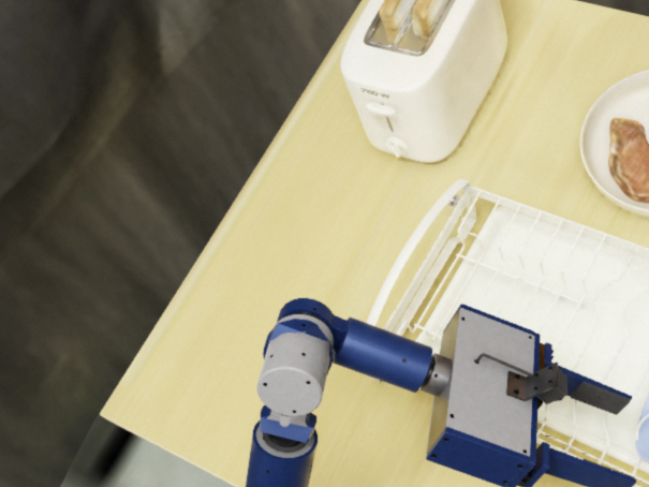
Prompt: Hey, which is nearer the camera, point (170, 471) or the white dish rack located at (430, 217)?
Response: the white dish rack located at (430, 217)

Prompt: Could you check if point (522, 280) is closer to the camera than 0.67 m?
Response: no

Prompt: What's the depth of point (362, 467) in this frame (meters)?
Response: approx. 1.12 m

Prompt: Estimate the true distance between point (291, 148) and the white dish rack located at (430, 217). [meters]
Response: approx. 0.34 m

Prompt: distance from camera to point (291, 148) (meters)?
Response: approx. 1.38 m

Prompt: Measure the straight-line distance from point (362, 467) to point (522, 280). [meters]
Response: approx. 0.29 m

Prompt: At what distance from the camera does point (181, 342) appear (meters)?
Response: approx. 1.28 m

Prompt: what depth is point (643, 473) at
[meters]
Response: approx. 1.03 m

